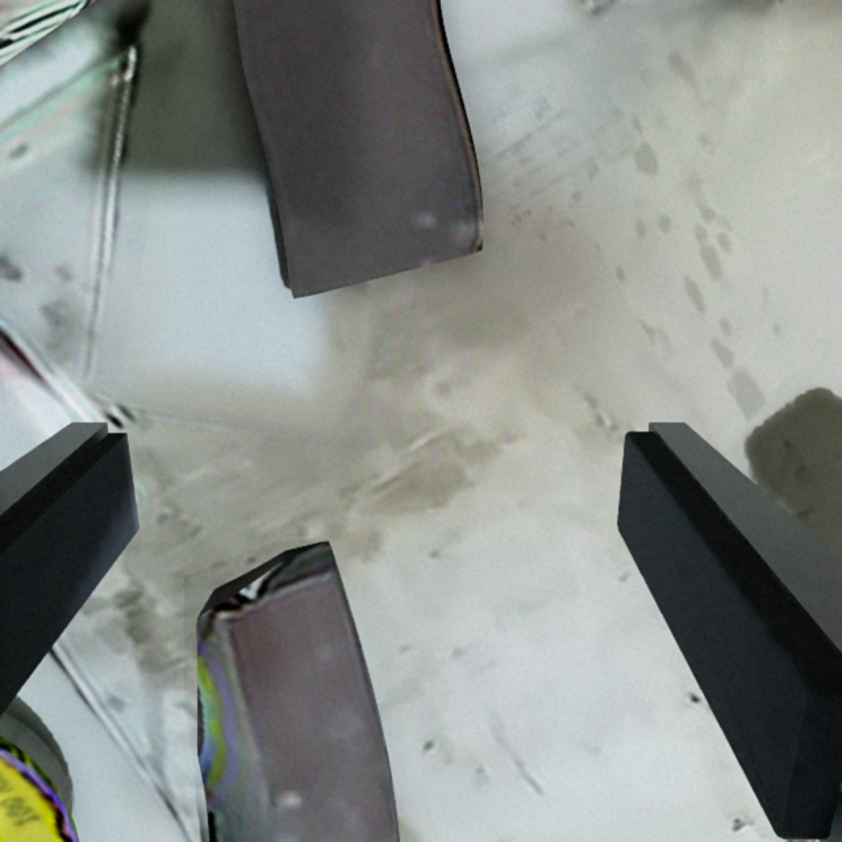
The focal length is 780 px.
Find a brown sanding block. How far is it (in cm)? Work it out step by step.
Position in the image: (254, 643)
Edge pixels: (197, 714), (373, 689)
Span in pixels = sqrt((373 - 197)**2 + (714 - 689)**2) = 178 px
Physical span ~ 4.9 cm
Depth = focal length * physical span / span in pixels = 780 * 4.9 / 178 = 21.5 cm
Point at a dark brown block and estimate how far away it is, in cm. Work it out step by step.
Position in the image: (366, 132)
Edge pixels: (264, 149), (465, 106)
Span in pixels = sqrt((465 - 264)**2 + (149 - 106)**2) = 206 px
Physical span ~ 4.9 cm
Depth = focal length * physical span / span in pixels = 780 * 4.9 / 206 = 18.6 cm
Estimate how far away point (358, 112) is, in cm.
18.2
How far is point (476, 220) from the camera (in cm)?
19.3
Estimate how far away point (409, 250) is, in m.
0.191
